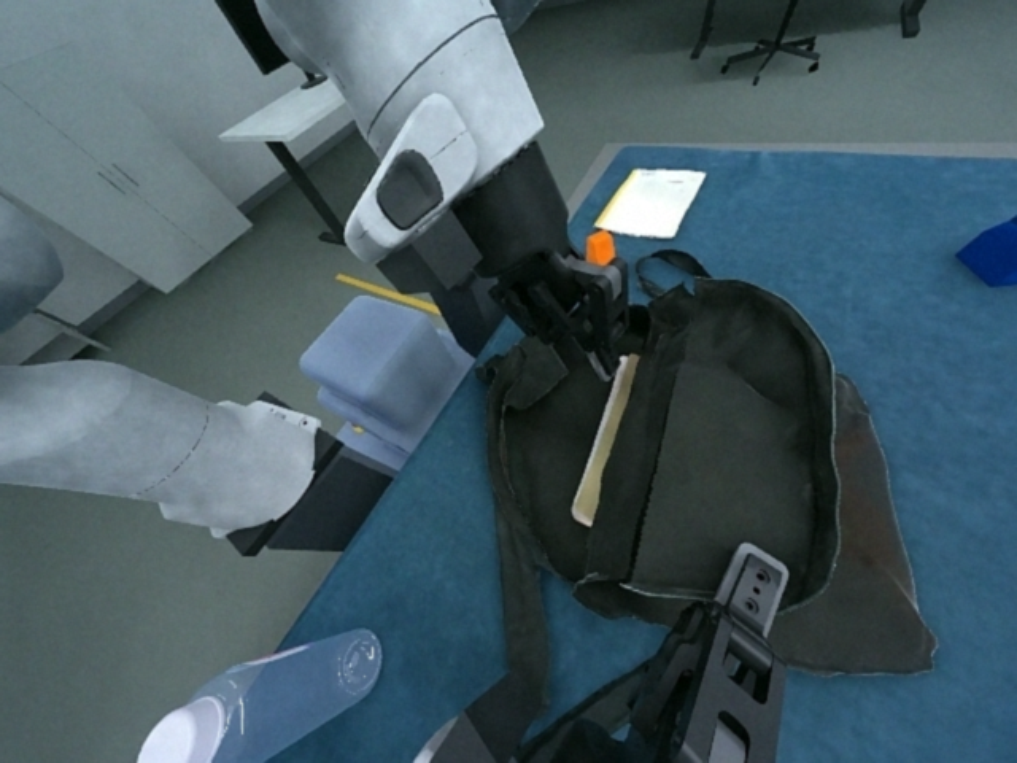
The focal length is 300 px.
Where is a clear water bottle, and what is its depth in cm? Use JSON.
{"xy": [340, 668], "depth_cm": 25.4}
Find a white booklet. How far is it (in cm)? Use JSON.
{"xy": [644, 196], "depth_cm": 59.2}
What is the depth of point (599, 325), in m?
0.20
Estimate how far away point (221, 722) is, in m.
0.18
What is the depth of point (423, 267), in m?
0.14
